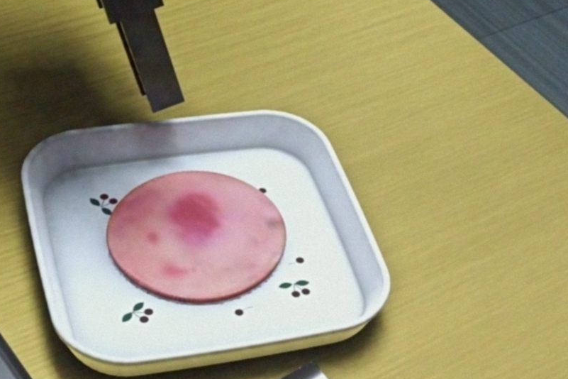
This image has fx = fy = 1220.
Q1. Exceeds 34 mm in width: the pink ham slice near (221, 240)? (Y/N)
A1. Y.

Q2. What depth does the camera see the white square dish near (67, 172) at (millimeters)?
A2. 587 mm.

